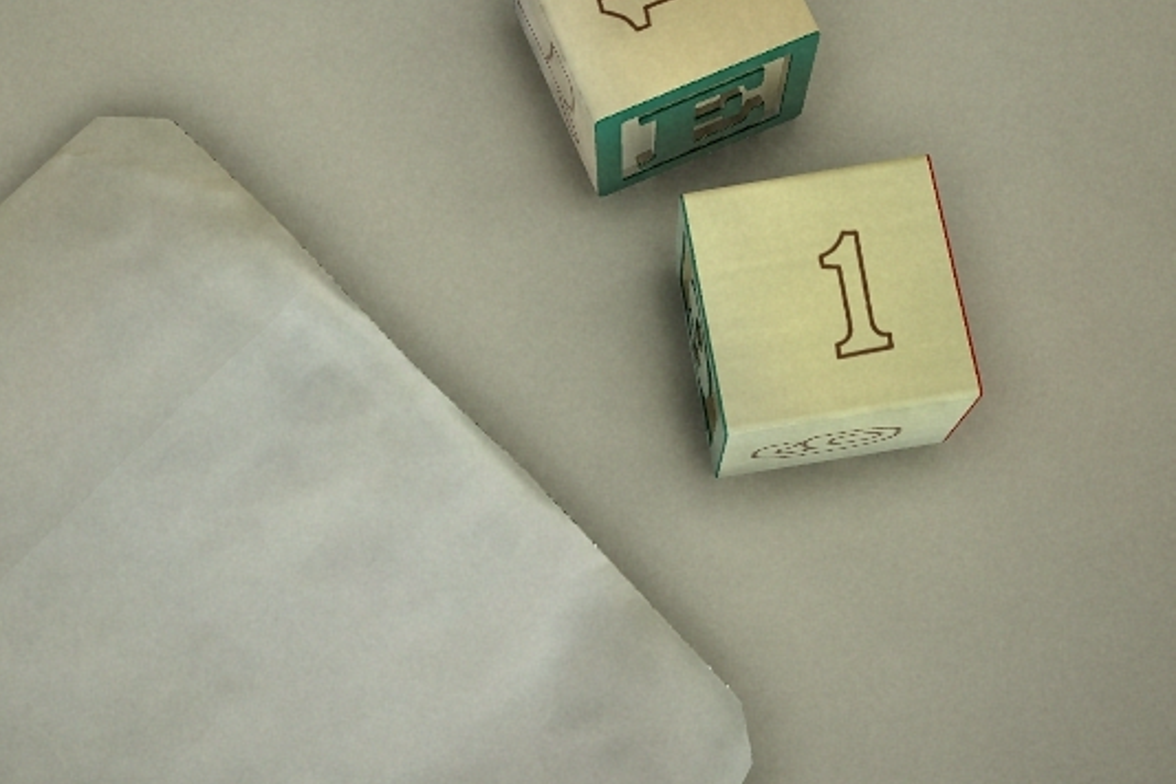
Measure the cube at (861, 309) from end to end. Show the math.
True span ≈ 3.4 cm
Edges: (689, 338), (960, 293)
Span in pixels = √((960 − 689)² + (338 − 293)²) = 275 px
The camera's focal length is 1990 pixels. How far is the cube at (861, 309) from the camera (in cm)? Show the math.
Depth = focal length × true span / span in pixels = 1990 × 3.4 / 275 = 24.6 cm
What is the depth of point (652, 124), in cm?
25.2
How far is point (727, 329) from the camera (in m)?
0.232
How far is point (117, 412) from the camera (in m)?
0.260
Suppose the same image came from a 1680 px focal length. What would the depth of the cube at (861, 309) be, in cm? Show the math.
Depth = focal length × true span / span in pixels = 1680 × 3.4 / 275 = 20.8 cm
